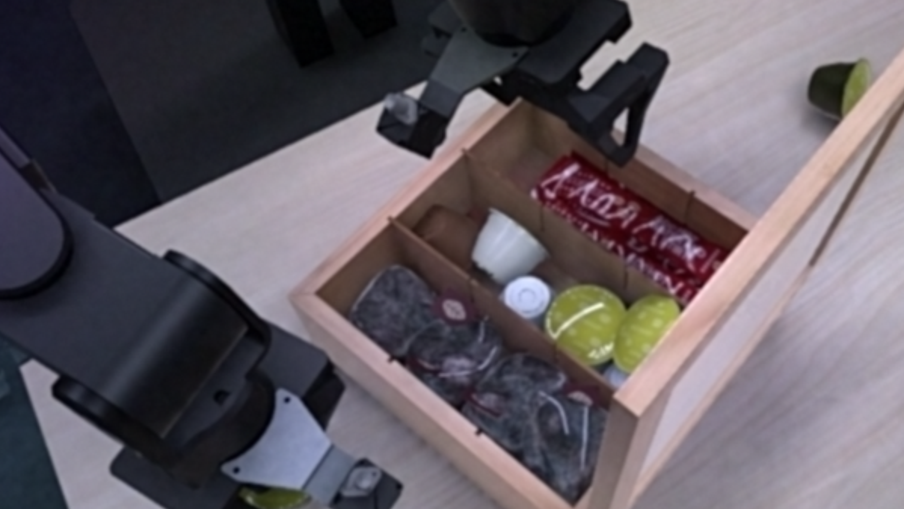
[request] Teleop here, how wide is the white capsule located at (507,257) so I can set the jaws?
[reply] About 4.3 centimetres
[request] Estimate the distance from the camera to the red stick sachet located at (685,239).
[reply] About 62.7 centimetres
